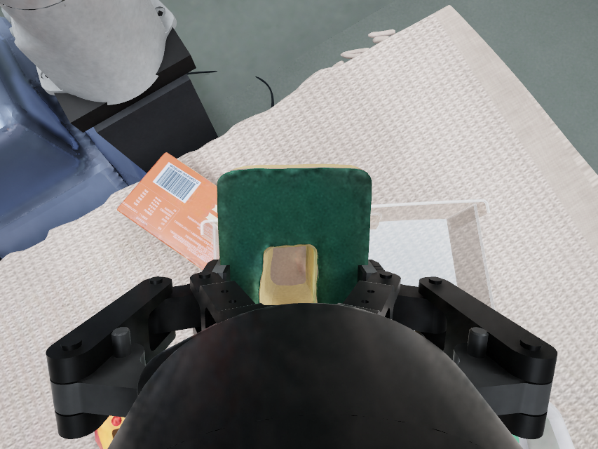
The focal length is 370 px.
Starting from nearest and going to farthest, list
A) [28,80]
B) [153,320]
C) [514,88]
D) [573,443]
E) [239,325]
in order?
1. [239,325]
2. [153,320]
3. [573,443]
4. [514,88]
5. [28,80]

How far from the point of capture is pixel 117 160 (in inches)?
26.93

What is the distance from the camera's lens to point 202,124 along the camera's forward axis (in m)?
0.601

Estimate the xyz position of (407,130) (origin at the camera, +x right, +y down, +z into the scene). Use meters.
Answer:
(0.137, -0.119, 0.475)

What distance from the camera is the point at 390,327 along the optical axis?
6.4cm

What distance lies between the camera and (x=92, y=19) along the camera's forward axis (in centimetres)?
35.2

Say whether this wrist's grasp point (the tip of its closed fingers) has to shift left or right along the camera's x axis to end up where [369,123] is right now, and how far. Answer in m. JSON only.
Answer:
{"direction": "right", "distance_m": 0.093}

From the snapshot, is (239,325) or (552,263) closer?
(239,325)

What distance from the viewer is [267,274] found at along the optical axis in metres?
0.195

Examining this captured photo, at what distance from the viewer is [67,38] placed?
0.357 m

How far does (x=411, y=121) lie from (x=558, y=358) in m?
0.323

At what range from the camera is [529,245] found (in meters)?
0.451

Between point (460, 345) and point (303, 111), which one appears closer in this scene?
point (460, 345)

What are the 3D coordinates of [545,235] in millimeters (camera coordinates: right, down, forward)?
(293, 13, 454)

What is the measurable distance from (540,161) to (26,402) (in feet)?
2.204

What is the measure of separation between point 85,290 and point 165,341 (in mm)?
357

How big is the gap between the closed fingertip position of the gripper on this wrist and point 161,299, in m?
0.077

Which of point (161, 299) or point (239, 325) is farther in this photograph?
point (161, 299)

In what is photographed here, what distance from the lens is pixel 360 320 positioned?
0.206ft

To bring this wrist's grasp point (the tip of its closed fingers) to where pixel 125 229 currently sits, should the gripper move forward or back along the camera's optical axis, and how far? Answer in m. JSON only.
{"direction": "forward", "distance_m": 0.250}

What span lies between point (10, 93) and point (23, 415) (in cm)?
39.3

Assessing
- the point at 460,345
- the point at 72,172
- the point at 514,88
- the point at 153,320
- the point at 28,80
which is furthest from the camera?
the point at 72,172

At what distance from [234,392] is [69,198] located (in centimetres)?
69.7

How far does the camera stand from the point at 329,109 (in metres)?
0.478

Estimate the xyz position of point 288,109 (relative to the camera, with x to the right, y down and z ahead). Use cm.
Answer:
(-1.4, -14.8, 47.8)

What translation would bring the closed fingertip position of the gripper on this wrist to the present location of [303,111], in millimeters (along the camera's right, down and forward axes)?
(8, -169, 282)

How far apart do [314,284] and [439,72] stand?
425mm
